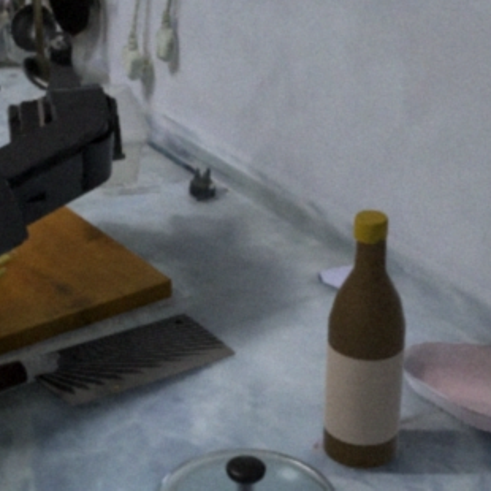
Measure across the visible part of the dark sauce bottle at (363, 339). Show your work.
True size ≈ 7.0 cm
Endpoints: (327, 338), (405, 341)
Apparent size = √((405 − 327)² + (341 − 338)²) = 78 px
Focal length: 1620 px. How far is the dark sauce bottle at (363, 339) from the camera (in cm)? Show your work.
Distance from the camera = focal length × true size / apparent size = 1620 × 7.0 / 78 = 145.4 cm
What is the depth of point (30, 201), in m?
1.597
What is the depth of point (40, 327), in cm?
170.4
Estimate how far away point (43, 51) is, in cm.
219.4
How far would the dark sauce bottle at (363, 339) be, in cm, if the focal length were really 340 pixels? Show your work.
Distance from the camera = focal length × true size / apparent size = 340 × 7.0 / 78 = 30.5 cm
